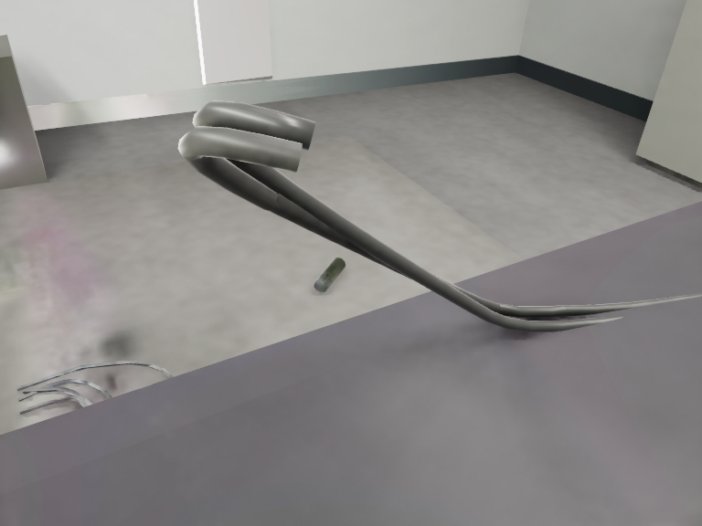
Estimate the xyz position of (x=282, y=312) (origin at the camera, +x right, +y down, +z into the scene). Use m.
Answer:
(-0.176, 0.129, 1.502)

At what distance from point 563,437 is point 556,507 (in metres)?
0.030

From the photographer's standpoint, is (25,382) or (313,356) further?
(25,382)

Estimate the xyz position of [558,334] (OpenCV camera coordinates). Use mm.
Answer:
(93, 32, 258)

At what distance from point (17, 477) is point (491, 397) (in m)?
0.166

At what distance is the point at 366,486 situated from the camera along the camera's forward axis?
18.9cm

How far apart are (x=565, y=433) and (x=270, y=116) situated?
169 mm

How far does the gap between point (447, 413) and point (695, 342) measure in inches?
4.94

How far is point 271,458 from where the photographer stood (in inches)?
7.72

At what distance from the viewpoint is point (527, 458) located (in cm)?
20.1

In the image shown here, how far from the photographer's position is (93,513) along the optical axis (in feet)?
0.579

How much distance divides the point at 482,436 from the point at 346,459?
5.0 centimetres

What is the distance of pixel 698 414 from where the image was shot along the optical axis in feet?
0.728

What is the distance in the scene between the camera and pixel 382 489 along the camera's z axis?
188 mm

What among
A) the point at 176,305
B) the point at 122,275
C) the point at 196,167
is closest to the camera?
the point at 196,167

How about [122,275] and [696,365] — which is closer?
[696,365]

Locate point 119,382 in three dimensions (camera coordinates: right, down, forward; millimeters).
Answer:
(-508, 261, 1272)

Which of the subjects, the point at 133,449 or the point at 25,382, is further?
the point at 25,382

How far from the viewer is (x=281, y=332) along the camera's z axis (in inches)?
56.50

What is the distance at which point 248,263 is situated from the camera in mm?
1688

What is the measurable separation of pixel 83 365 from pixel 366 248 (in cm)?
130.4

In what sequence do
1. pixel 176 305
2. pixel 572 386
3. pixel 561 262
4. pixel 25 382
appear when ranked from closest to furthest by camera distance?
pixel 572 386 → pixel 561 262 → pixel 25 382 → pixel 176 305

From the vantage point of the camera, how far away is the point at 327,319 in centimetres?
148.8
